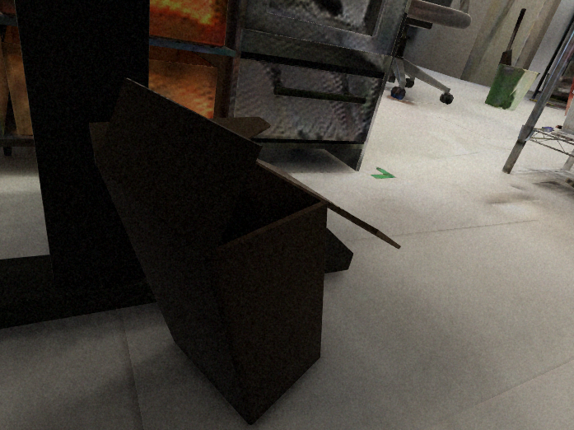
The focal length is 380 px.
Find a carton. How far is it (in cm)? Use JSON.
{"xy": [262, 309], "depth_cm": 24.4}
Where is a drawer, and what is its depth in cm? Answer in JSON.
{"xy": [351, 108], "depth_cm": 80.5}
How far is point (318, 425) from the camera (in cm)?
33.0
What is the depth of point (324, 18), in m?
0.692
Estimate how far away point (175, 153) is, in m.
0.190
